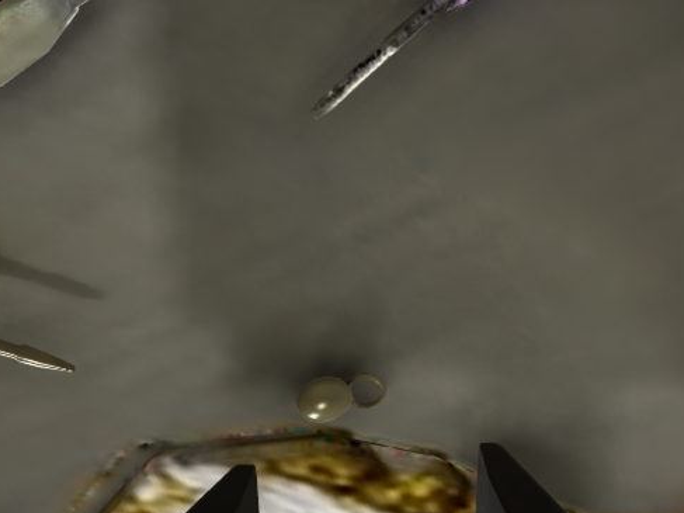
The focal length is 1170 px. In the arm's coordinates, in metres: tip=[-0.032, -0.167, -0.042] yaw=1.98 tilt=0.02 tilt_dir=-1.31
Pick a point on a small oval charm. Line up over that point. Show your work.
Small oval charm: at (326, 395)
Where the gripper would land: (372, 385)
Error right in the image ≈ -0.007 m
Error up in the image ≈ 0.002 m
Image right, in the arm's axes = (cos(yaw), sin(yaw)) = (cos(1.98), sin(1.98)) = (-0.398, 0.917)
Image up, in the arm's axes = (-sin(yaw), cos(yaw)) = (-0.917, -0.398)
Move = error right × image right + error up × image up = -0.007 × (-0.398, 0.917) + 0.002 × (-0.917, -0.398) = (0.001, -0.007) m
New position = tip + move = (-0.032, -0.167) + (0.001, -0.007) = (-0.031, -0.174) m
Distance to move = √(0.001² + (-0.007)²) = 0.007 m
Lined up before moving (within 0.02 m)? 0.007 < 0.02, so yes
